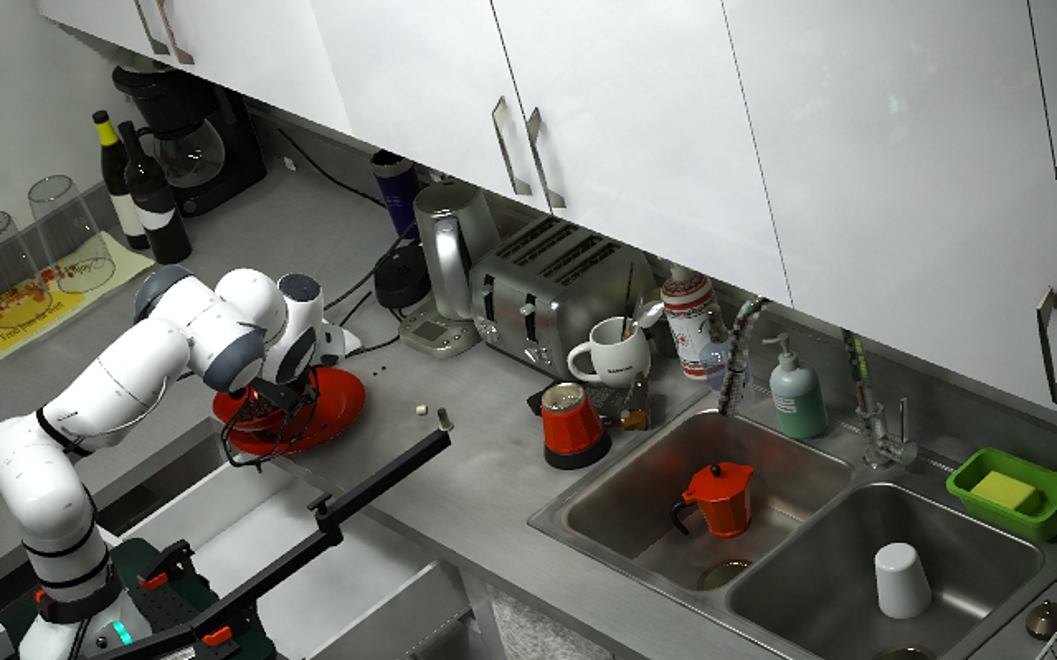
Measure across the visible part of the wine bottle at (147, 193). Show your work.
Real size: about 7.8 cm
Edge pixels: (132, 199), (169, 185)
Apparent size = sqrt((169 - 132)^2 + (199 - 185)^2) = 40 px
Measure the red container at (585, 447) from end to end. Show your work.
Real size: about 14.1 cm
Edge pixels: (575, 383), (578, 468)
Apparent size = sqrt((578 - 575)^2 + (468 - 383)^2) = 85 px
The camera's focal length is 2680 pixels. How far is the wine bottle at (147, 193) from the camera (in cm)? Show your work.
Depth = focal length * real size / apparent size = 2680 * 7.8 / 40 = 522.6 cm
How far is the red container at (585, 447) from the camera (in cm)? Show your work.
Depth = focal length * real size / apparent size = 2680 * 14.1 / 85 = 444.6 cm
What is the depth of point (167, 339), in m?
3.892
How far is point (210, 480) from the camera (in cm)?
483.8
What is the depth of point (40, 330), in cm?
524.7
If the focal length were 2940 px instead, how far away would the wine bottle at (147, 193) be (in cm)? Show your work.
Depth = focal length * real size / apparent size = 2940 * 7.8 / 40 = 573.3 cm
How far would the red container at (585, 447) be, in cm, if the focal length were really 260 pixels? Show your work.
Depth = focal length * real size / apparent size = 260 * 14.1 / 85 = 43.1 cm
